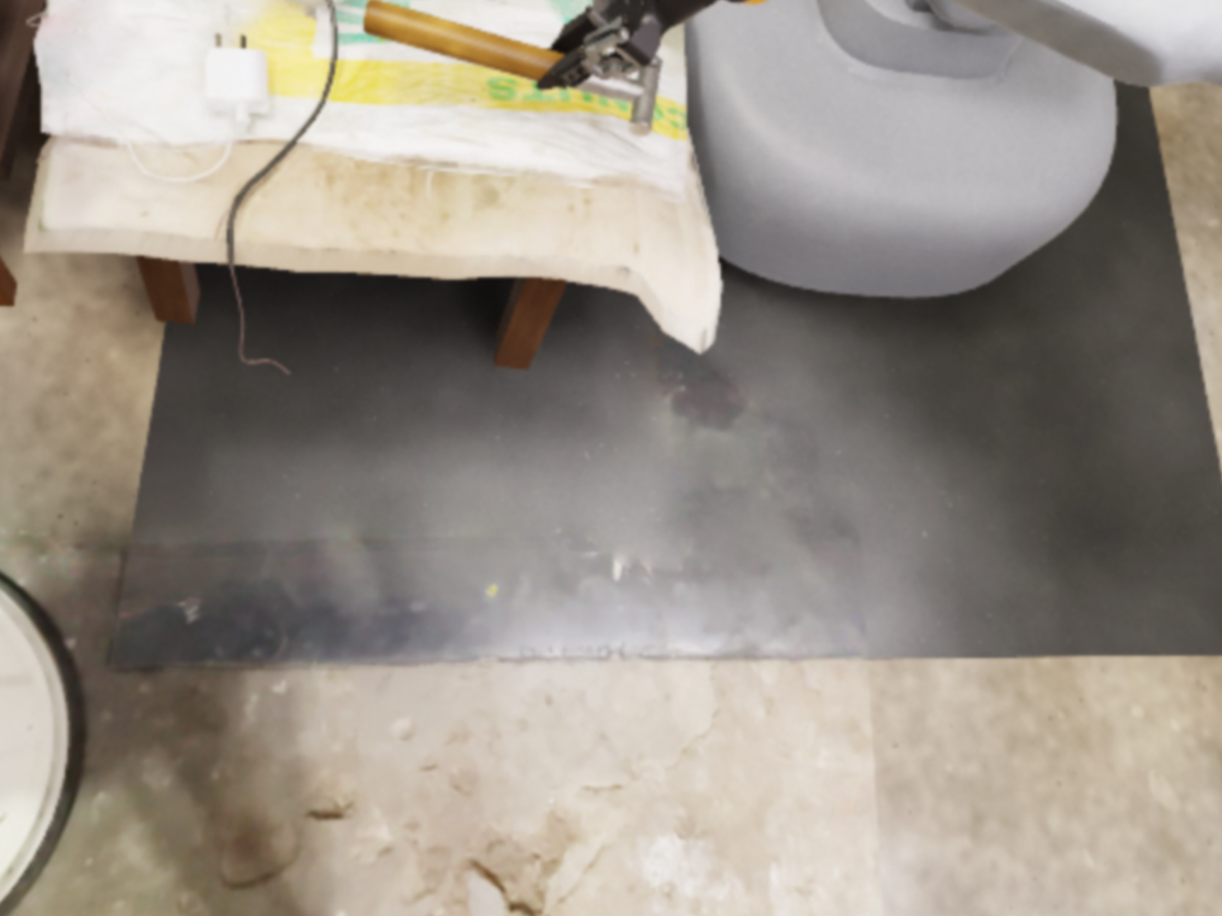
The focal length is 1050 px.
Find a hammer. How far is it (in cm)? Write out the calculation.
Position in the image: (485, 44)
Endpoints: (364, 14), (549, 67)
Size in the image = sqrt((549 - 364)^2 + (67 - 14)^2) = 192 px
Real size: about 14.7 cm
Distance from the camera = focal length * real size / size in the image = 1050 * 14.7 / 192 = 80.4 cm
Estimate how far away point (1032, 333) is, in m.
1.398
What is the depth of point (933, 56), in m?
1.117
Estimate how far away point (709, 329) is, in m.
0.954
